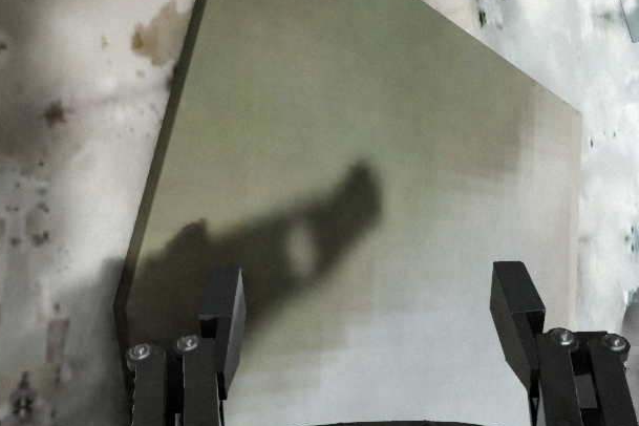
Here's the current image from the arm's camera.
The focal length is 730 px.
The forward distance from the fingertips along the gripper's axis to the spot at pixel <511, 175> is fourteen centimetres.
To be in line with the spot at pixel <288, 422>, the fingertips should slide two centimetres to the left.
Seen from the wrist camera, the spot at pixel <288, 422> sits off the gripper axis vertically, at seven centimetres down.
